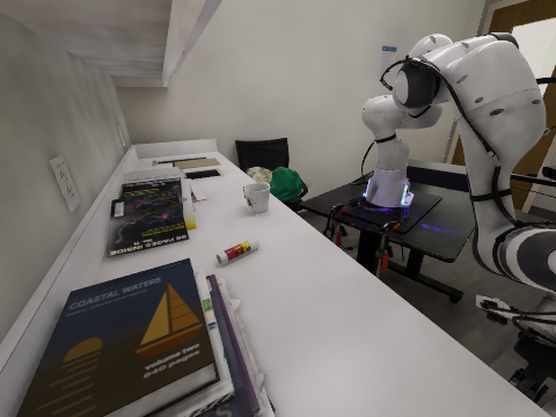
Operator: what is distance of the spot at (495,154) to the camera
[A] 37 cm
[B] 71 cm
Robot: A
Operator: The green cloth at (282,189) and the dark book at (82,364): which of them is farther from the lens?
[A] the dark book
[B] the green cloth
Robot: B
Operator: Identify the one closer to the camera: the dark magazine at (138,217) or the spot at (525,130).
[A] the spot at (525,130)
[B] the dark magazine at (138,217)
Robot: A
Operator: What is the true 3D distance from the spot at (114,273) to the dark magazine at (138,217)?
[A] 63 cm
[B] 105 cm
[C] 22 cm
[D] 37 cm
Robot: C
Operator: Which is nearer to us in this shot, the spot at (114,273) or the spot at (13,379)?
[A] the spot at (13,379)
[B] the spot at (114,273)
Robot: A
